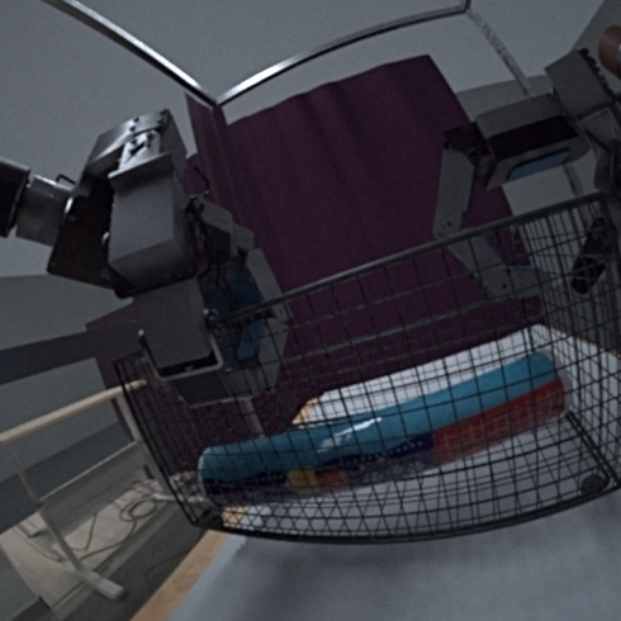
What's the depth of the surface at 14,185 in this frame? Give it in meters. Approximately 0.109 m
What's the distance to the surface at 577,123 from the camera position? Give it in meters. Approximately 0.112 m
what is distance of the black wire basket at 588,491 to the camera
Give it in meters. Approximately 0.105 m
the depth at the surface at 615,382? Give it in meters. Approximately 0.232 m
